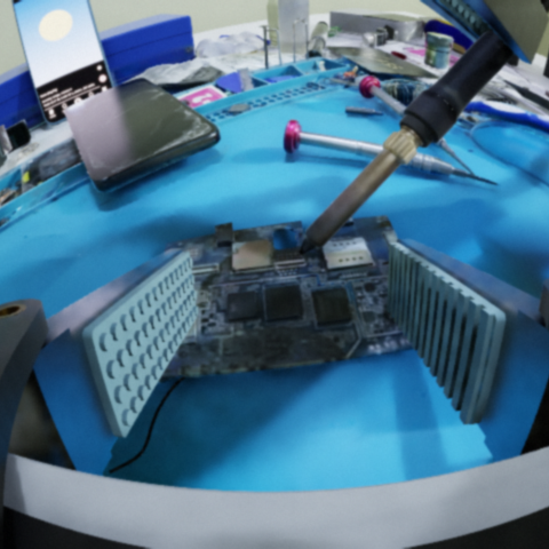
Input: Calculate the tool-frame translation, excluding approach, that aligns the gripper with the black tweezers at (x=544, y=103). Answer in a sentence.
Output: Aligning the claw with the black tweezers at (x=544, y=103) in the gripper's own frame takes 10.0 in to the right and 5.0 in up.
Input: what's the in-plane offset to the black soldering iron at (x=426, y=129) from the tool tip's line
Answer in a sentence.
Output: In the plane perpendicular to the gripper's axis, the tool must move to align with the black soldering iron at (x=426, y=129) by 1.8 in to the right and 2.0 in up.
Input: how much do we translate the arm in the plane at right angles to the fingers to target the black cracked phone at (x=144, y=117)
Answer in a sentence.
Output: Getting the TCP in line with the black cracked phone at (x=144, y=117) takes 3.6 in to the left and 2.9 in up.
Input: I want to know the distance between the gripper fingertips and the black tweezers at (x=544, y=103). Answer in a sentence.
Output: The black tweezers at (x=544, y=103) sit 13.3 in from the gripper's fingertips.
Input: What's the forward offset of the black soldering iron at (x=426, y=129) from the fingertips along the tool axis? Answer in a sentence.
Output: The fingertips would draw level with the black soldering iron at (x=426, y=129) after a forward move of 0.3 in.
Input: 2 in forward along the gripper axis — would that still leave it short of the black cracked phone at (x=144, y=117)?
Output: yes
